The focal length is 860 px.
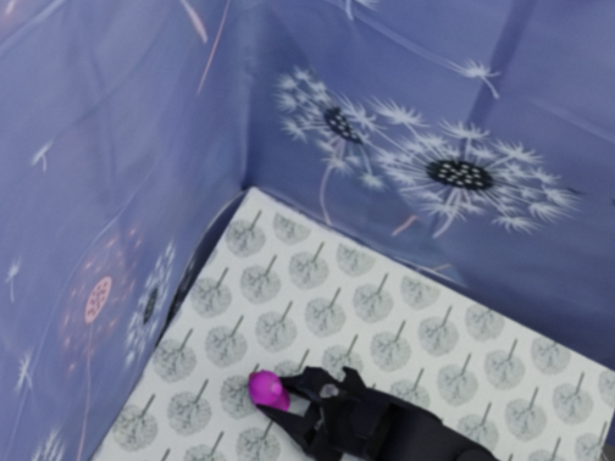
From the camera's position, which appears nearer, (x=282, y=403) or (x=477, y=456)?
(x=477, y=456)

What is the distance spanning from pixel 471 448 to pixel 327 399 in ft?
0.481

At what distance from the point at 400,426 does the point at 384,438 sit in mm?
23

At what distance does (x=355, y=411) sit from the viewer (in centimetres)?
87.6

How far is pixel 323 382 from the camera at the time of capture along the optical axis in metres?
0.837

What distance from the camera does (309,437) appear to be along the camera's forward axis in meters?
0.892

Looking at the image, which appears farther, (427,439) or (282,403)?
(282,403)

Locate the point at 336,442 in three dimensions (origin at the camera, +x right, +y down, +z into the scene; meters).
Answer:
(0.029, 0.218, 0.888)

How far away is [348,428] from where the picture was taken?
34.55 inches

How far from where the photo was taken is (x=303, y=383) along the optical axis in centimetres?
83.8

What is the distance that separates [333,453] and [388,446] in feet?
0.261

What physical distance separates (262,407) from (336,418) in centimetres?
9.5

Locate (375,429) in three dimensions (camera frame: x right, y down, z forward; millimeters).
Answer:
(67, 200, 862)

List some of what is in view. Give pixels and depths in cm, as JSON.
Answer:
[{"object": "magenta toy", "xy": [276, 394], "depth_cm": 93.8}]

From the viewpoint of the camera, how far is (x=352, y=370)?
35.82 inches

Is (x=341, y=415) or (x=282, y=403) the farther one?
(x=282, y=403)

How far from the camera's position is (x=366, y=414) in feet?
2.857

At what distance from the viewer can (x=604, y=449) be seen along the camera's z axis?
5.847 ft
